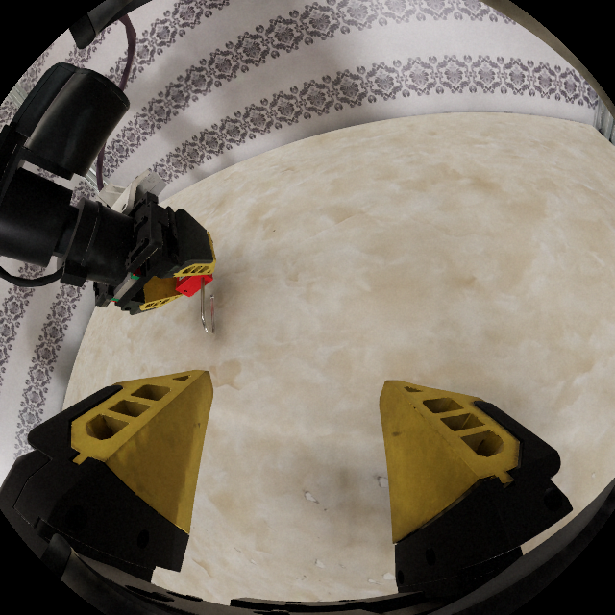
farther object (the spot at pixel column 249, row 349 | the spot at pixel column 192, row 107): the spot at pixel column 192, row 107
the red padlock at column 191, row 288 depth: 0.242 m
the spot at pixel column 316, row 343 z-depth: 0.194 m
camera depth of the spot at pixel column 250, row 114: 0.370 m
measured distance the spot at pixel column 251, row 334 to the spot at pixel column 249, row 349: 0.014 m
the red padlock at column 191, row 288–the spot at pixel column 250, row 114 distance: 0.364 m
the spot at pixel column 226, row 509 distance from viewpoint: 0.151 m
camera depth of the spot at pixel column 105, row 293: 0.156 m
